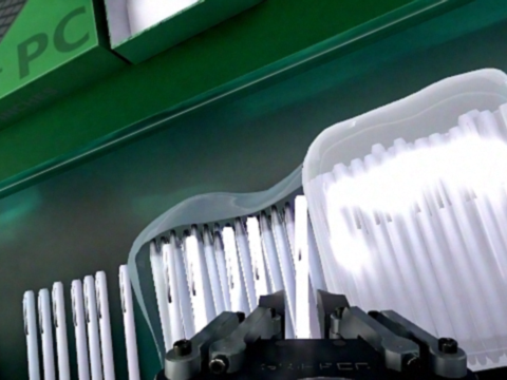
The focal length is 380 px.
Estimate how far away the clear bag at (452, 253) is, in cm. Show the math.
Physical size ≈ 14.3 cm
Opposite edges: (394, 101), (496, 367)
Apparent size = √((496 - 394)² + (367 - 101)²) = 285 px
Depth = focal length · physical size / apparent size = 380 · 14.3 / 285 = 19.1 cm
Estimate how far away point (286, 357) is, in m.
0.120
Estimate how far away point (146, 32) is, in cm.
31.5
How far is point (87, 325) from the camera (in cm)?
33.7
